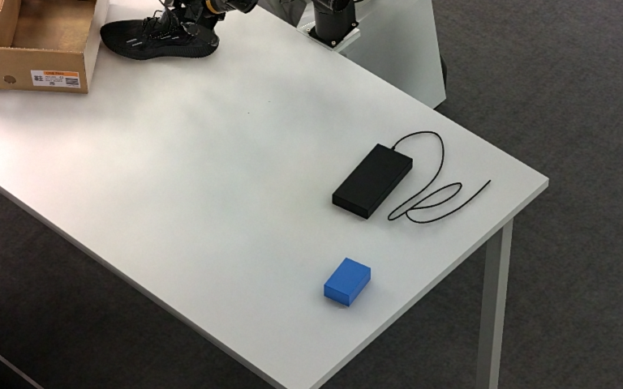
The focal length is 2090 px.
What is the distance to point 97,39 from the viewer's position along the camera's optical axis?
4764 mm

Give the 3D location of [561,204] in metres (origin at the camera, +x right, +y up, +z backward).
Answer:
(0.654, -0.027, -5.477)

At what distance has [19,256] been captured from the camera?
535.7 centimetres

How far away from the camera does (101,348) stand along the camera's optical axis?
5.140 m

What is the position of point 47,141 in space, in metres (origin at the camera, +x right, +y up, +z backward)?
(-0.577, 0.116, -4.575)

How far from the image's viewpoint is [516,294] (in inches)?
207.02

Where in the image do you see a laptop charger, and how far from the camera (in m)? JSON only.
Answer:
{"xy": [392, 165], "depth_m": 4.475}

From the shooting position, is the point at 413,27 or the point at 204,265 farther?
the point at 413,27

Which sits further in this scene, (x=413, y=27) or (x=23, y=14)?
(x=413, y=27)

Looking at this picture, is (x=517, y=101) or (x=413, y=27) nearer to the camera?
(x=413, y=27)

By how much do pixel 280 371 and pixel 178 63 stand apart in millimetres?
935

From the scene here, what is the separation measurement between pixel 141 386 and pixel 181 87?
2.623 ft

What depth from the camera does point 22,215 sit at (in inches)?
214.84

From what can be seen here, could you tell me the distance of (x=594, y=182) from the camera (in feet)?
18.152

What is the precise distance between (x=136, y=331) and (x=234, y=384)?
11.76 inches

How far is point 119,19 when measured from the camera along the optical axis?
4857mm

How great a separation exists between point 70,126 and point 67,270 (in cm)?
79.7

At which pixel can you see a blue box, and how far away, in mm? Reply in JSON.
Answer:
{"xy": [351, 278], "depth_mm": 4242}

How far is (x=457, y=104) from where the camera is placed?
226.26 inches
